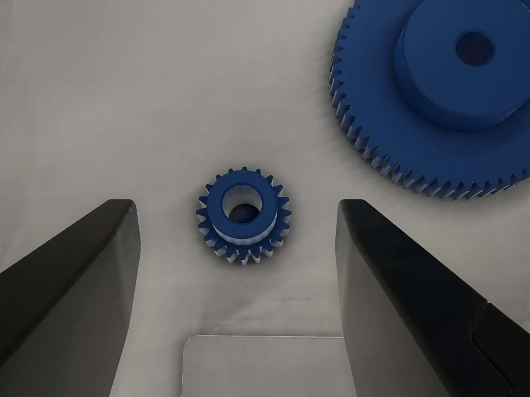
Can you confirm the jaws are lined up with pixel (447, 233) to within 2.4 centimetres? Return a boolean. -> False
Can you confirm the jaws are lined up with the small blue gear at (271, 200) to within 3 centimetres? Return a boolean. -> True
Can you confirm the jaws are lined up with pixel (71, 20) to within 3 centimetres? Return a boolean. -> False
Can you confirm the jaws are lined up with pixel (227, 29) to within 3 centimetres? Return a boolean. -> True
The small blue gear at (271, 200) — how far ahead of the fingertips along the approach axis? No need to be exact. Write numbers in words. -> Three centimetres.
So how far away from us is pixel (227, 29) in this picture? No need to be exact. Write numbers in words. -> Sixteen centimetres.
